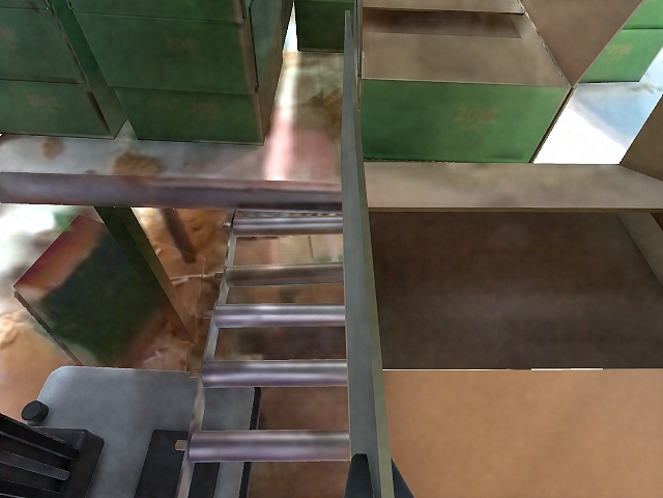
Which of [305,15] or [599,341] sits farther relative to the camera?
[305,15]

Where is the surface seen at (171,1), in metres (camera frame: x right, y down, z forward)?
(-0.166, -0.256, 0.413)

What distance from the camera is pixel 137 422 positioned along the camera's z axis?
2.758ft

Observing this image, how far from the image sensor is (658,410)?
0.445 feet

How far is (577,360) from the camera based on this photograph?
202 millimetres

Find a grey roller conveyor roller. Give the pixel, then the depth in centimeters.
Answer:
(276,446), 36.6 centimeters

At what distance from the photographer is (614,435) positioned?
134mm

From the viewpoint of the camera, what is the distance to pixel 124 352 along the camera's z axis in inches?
44.44

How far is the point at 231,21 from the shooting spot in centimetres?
42.6

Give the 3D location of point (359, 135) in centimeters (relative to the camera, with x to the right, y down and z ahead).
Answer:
(0.9, -3.7, 13.2)

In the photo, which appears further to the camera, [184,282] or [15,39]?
[184,282]

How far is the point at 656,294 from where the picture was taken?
22.8cm

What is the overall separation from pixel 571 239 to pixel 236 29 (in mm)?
389

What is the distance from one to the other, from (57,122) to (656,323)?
0.682m

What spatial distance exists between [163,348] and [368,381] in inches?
46.64

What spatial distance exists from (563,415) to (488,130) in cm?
31.6

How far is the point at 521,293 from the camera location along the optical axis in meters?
0.227

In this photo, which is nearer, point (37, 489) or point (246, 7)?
point (246, 7)
